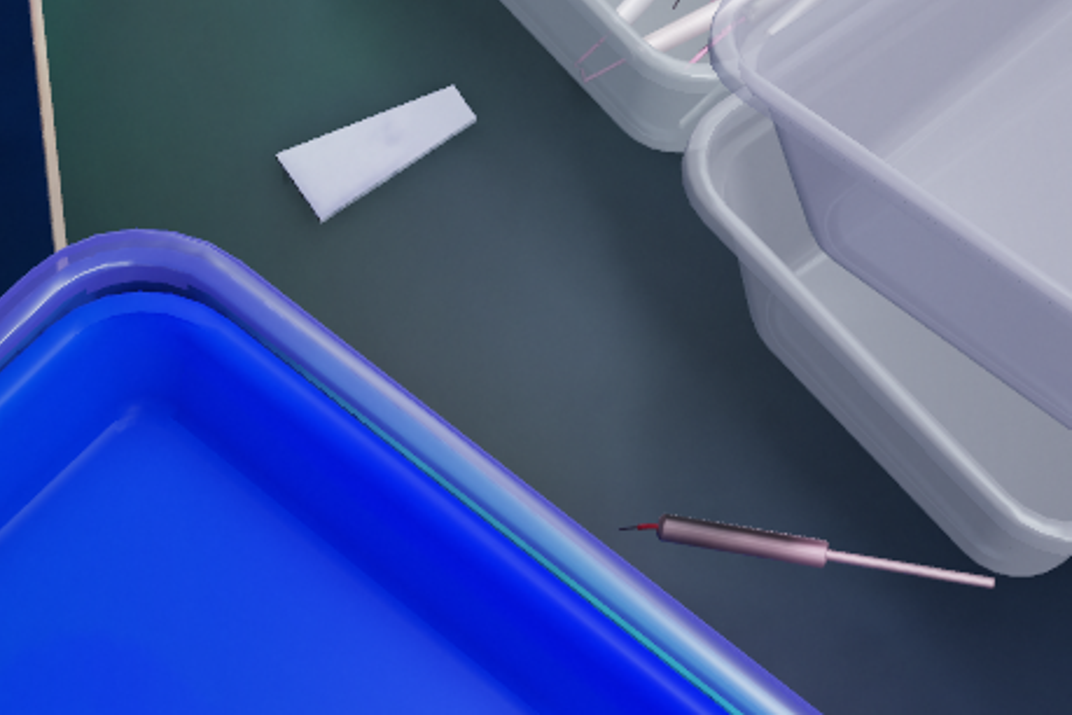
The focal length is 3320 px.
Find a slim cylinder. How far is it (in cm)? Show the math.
Position in the image: (692, 533)
Endpoints: (641, 523), (994, 583)
Apparent size = √((994 − 641)² + (583 − 523)²) = 358 px
Real size ≈ 7.6 cm
Depth = focal length × real size / apparent size = 3320 × 7.6 / 358 = 70.5 cm
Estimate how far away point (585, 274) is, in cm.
81.0
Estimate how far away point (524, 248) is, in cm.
81.3
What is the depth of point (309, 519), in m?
0.670
